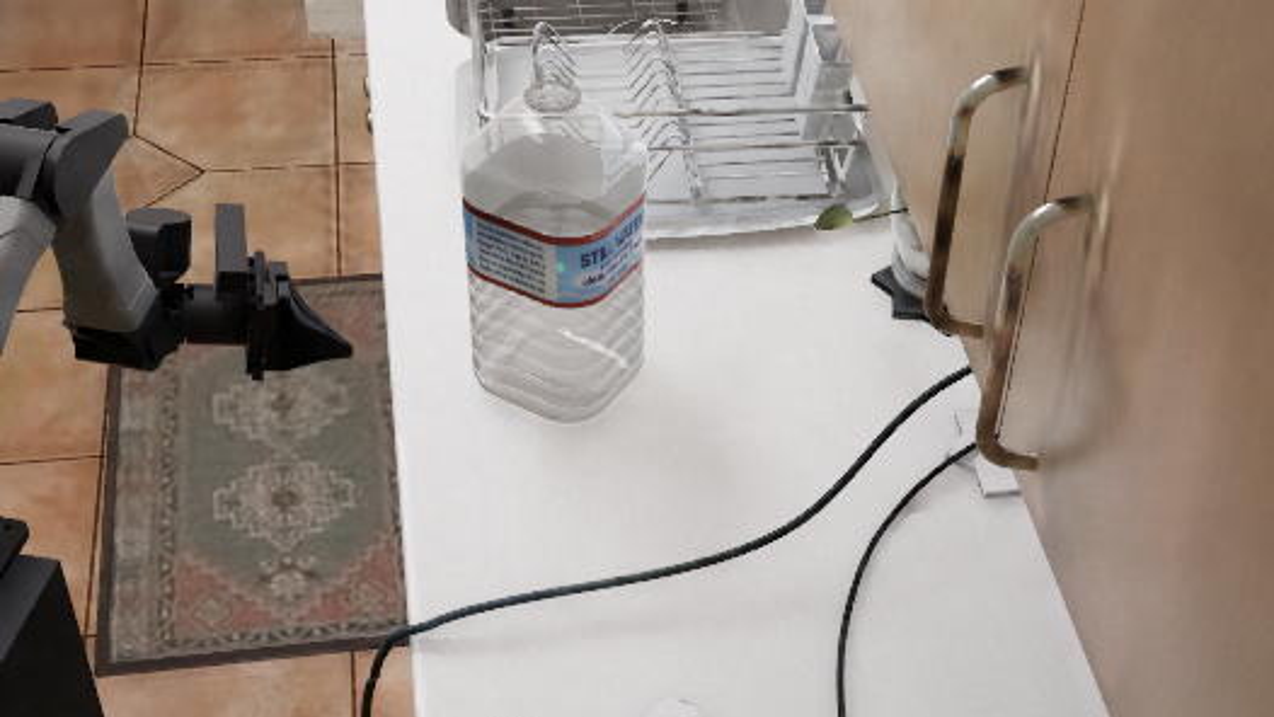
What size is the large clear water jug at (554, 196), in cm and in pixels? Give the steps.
Physical size ≈ 30.4 cm
Opposite edges: (554, 66), (554, 423)
Apparent size = 423 − 66 = 357 px
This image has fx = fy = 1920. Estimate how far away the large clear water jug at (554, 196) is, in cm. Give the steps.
Depth = focal length × physical size / apparent size = 1920 × 30.4 / 357 = 163.5 cm
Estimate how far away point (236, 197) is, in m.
3.395
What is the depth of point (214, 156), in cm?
347.9
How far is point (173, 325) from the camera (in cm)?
171.2
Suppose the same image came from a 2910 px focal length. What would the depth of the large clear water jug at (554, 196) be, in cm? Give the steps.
Depth = focal length × physical size / apparent size = 2910 × 30.4 / 357 = 247.8 cm
